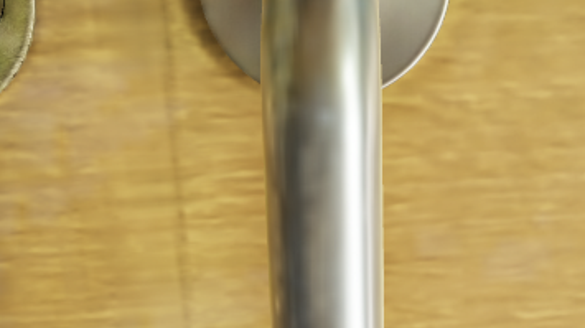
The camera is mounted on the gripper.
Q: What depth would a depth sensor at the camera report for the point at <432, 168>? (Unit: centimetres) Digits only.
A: 20.5
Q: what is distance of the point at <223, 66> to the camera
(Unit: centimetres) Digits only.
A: 20.3
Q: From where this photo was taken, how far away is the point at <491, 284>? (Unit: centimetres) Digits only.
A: 21.0
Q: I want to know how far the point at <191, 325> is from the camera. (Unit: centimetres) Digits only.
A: 21.5
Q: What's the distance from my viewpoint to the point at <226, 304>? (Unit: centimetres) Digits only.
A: 21.4
